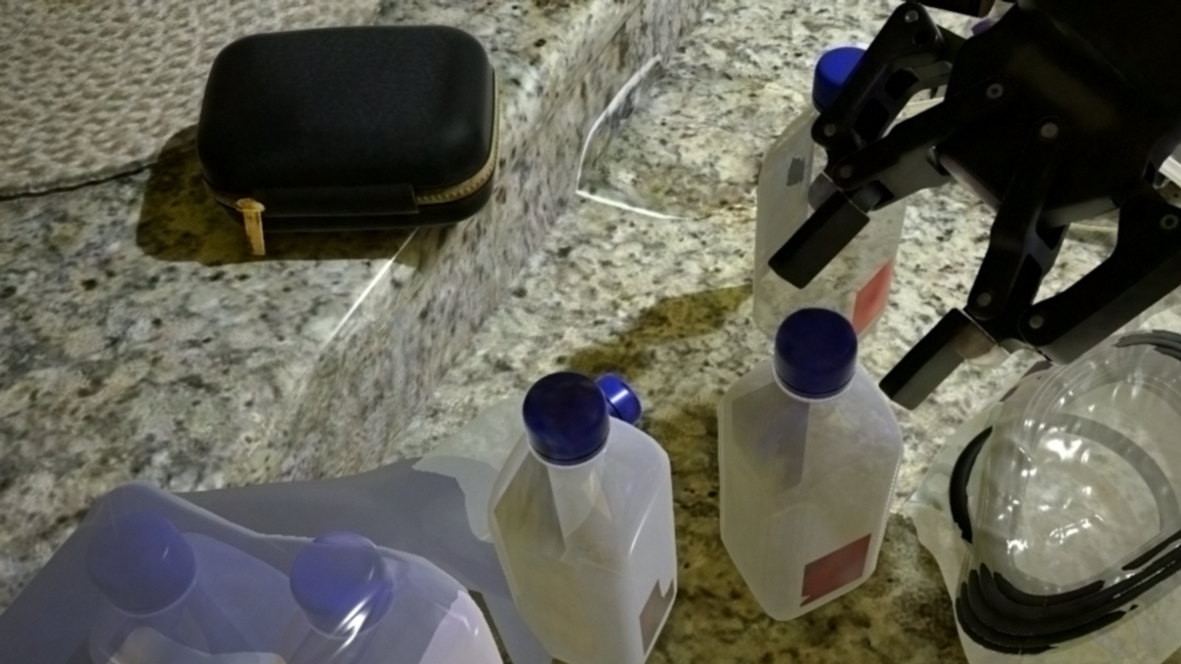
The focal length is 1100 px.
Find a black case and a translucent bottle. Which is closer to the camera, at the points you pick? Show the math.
Black case: pixel (300, 126), depth ≈ 49.4 cm
Translucent bottle: pixel (795, 481), depth ≈ 42.6 cm
Depths: 42.6 < 49.4
Answer: translucent bottle
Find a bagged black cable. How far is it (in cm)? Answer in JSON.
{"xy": [1167, 455], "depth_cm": 53.8}
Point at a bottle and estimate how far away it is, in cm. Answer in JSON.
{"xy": [608, 615], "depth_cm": 45.1}
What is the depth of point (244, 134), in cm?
49.3
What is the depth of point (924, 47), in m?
0.389
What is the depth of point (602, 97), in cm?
70.4
